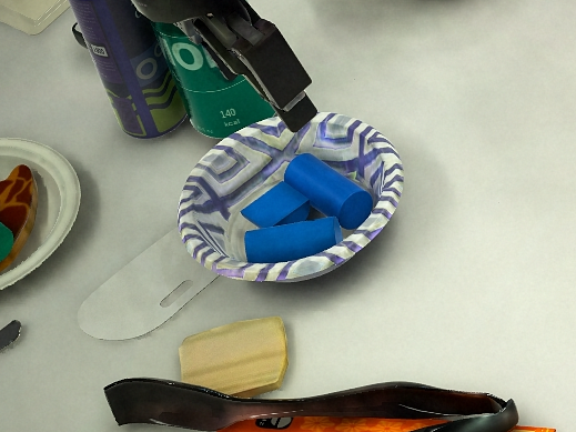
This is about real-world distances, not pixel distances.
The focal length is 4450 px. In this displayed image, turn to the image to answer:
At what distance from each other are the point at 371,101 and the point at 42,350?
11.21 inches

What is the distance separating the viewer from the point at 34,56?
10.249ft

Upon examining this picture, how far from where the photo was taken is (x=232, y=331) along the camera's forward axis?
2.858 m

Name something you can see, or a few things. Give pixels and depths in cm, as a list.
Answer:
- blue cylinder [316, 176]: 290.6 cm

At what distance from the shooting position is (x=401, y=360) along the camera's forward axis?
2.808 m

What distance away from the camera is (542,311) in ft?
9.202

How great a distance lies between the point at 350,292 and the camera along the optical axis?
2.865 metres

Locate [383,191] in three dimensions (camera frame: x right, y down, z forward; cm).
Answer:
(6.2, -1.6, 286.8)

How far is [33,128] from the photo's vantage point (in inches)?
120.79

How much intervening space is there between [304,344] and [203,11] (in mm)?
244

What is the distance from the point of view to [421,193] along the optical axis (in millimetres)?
2913

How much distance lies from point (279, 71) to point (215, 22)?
49mm

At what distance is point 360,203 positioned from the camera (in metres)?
2.893

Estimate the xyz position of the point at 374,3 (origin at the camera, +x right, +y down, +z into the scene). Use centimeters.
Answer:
(6.0, -14.6, 306.4)

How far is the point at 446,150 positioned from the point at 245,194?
136mm

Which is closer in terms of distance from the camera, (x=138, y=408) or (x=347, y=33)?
(x=138, y=408)
